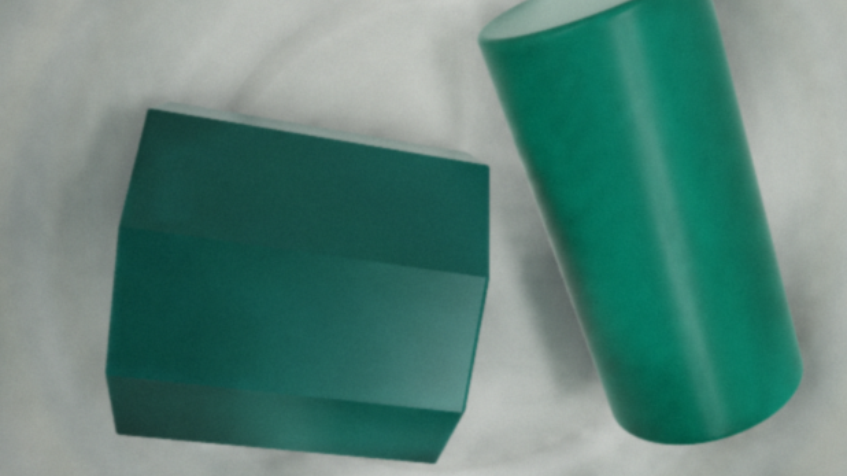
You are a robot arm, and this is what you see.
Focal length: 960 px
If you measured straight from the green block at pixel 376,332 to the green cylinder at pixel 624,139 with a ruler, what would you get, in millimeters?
Around 37 mm, point to point.
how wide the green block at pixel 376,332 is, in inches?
Roughly 1.6 in.
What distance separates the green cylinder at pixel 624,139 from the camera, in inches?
I'd say 4.5 in.
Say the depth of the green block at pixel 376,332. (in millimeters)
That's 108 mm.
